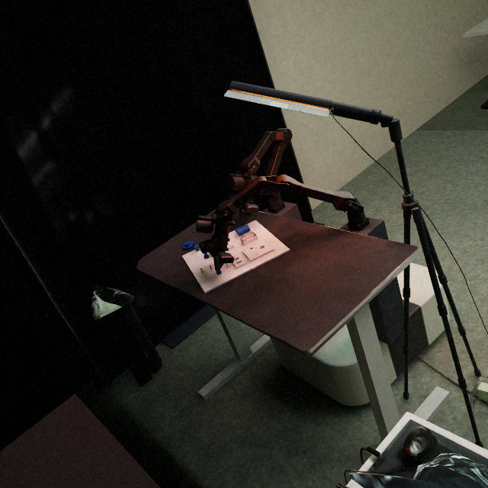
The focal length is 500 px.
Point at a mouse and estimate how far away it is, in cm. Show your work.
Location: (413, 447)
Opposite edges: (410, 459), (426, 427)
Size in pixels = sqrt((426 - 410)^2 + (459 - 427)^2) = 36 px
Real size ≈ 9.4 cm
Depth = focal length * real size / size in pixels = 500 * 9.4 / 36 = 130.6 cm
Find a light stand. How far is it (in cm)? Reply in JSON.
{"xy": [319, 105], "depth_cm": 165.2}
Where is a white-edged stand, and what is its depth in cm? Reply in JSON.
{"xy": [440, 430], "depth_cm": 131.6}
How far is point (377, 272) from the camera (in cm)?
170.6
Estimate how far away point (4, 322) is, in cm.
278.5
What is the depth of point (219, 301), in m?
1.878
